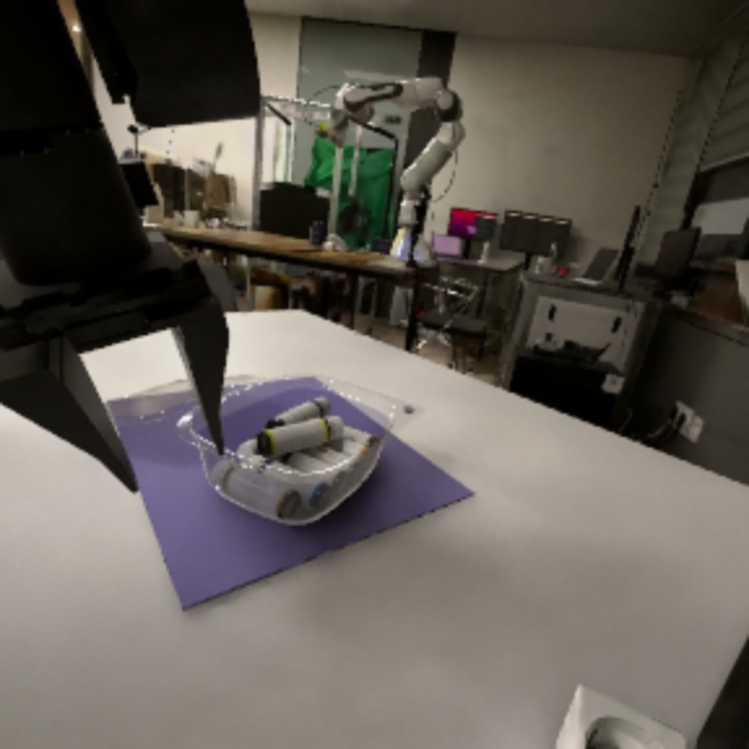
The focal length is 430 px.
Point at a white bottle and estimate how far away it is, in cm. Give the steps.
Location: (287, 443)
Endpoints: (257, 446), (330, 428)
Size in pixels = sqrt((330 - 257)^2 + (446 - 428)^2) = 75 px
True size ≈ 6.5 cm
Distance from the camera = focal length * true size / size in pixels = 430 * 6.5 / 75 = 37.3 cm
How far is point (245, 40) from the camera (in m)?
0.17
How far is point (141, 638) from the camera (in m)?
0.24
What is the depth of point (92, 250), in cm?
18.2
